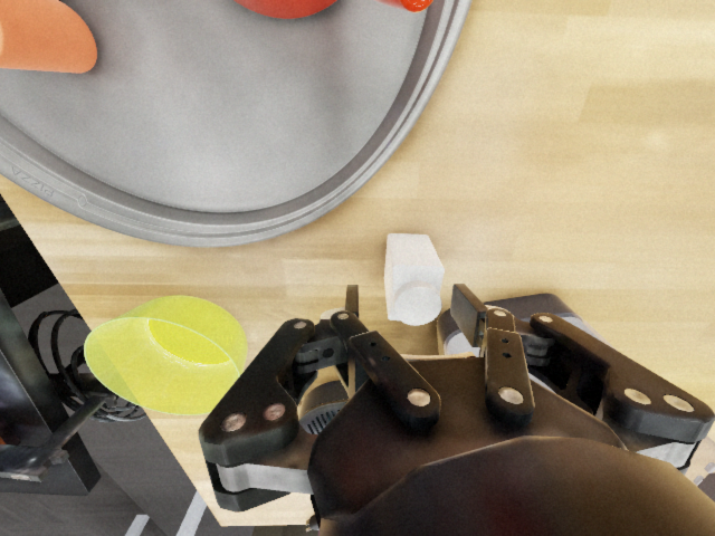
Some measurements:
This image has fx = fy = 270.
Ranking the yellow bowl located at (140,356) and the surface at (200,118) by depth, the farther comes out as the yellow bowl located at (140,356).
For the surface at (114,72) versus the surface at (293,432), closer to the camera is the surface at (293,432).
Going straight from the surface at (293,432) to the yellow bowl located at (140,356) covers 275 millimetres.
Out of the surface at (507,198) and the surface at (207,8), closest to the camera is the surface at (207,8).
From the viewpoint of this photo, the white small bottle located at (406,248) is 189 millimetres away.
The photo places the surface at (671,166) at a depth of 179 millimetres.
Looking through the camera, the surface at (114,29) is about 161 millimetres away.
